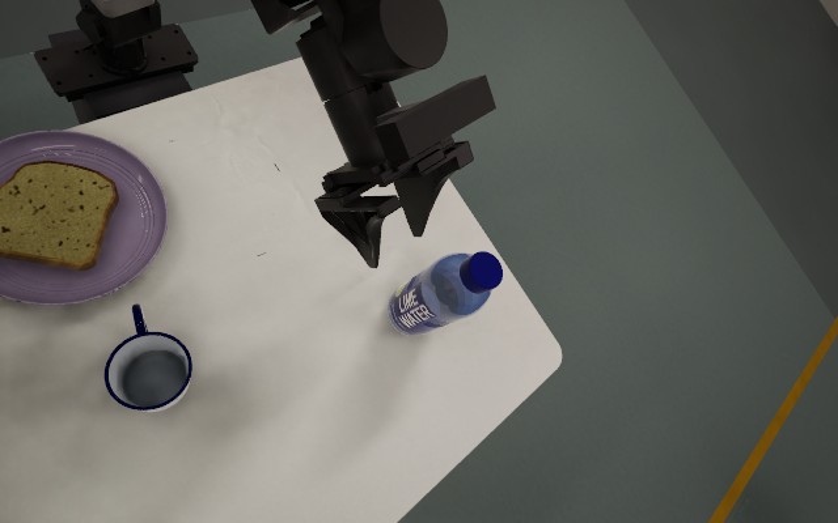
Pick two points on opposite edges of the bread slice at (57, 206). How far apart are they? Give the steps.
Physical span ≈ 11.6 cm
Edges: (48, 265), (64, 162)
Span in pixels = √((64 − 48)² + (265 − 162)²) = 104 px
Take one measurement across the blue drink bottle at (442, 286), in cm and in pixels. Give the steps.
Physical span ≈ 6.9 cm
Edges: (433, 262), (456, 320)
Span in pixels = √((456 − 433)² + (320 − 262)²) = 62 px
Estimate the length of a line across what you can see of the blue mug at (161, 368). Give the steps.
Physical span ≈ 7.1 cm
Edges: (116, 347), (189, 382)
Span in pixels = √((189 − 116)² + (382 − 347)²) = 81 px
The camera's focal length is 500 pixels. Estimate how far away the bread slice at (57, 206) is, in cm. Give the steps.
Depth = focal length × physical span / span in pixels = 500 × 11.6 / 104 = 55.8 cm
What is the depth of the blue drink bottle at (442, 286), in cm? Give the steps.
Depth = focal length × physical span / span in pixels = 500 × 6.9 / 62 = 55.6 cm
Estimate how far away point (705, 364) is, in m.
2.030
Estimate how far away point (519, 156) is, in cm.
195.9
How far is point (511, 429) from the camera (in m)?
1.584
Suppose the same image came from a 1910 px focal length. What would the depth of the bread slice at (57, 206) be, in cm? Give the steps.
Depth = focal length × physical span / span in pixels = 1910 × 11.6 / 104 = 213.0 cm
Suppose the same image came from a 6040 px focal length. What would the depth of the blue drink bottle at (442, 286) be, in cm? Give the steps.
Depth = focal length × physical span / span in pixels = 6040 × 6.9 / 62 = 672.2 cm
